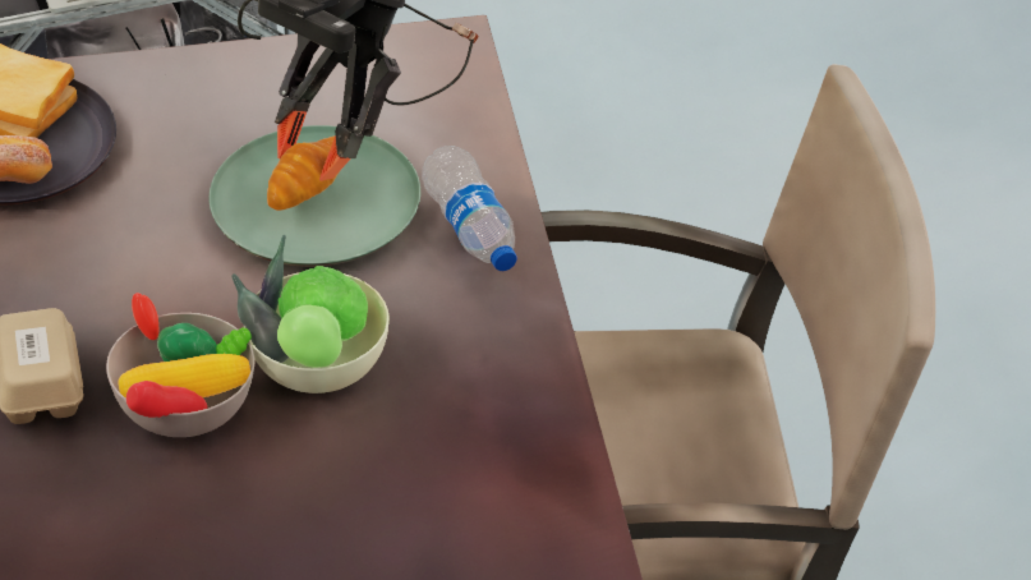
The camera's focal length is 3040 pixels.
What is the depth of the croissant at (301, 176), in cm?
384.0
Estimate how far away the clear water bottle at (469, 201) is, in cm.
377.2
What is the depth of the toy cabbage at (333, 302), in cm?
352.9
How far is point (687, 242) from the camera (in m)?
3.94
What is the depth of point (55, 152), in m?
3.86
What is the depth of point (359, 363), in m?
3.48
